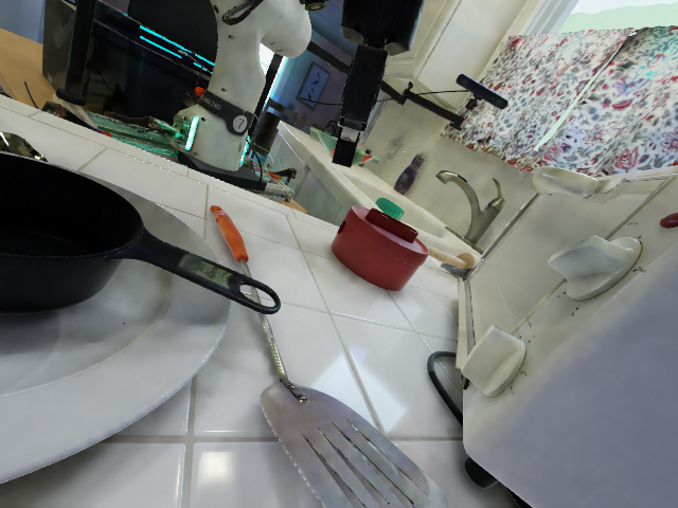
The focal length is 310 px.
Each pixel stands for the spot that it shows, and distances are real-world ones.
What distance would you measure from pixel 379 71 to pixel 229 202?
22.1cm

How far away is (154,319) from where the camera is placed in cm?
15.4

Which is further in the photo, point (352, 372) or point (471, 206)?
point (471, 206)

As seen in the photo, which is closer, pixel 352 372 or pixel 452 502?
pixel 452 502

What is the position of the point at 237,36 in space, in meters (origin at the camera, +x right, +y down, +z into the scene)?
(-0.199, -0.425, 0.591)

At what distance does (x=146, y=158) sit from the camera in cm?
36.0

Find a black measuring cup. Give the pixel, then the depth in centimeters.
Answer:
[35,252], 15.2 centimeters

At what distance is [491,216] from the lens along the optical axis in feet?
3.795

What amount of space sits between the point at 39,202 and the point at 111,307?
0.247ft

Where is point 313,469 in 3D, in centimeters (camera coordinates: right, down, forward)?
(-1.0, 7.9, 11.3)

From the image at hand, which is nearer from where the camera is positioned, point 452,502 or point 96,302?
point 96,302

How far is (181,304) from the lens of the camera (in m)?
0.165

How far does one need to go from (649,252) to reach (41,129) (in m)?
0.471

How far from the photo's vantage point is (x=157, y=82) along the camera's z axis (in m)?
0.757

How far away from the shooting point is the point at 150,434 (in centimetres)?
12.2

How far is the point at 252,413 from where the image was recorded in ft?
0.503

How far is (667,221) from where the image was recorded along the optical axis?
146 millimetres

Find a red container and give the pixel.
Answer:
(358, 237)

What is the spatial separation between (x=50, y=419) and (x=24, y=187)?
13.4 cm

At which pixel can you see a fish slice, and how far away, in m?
[284, 399], 0.156 m
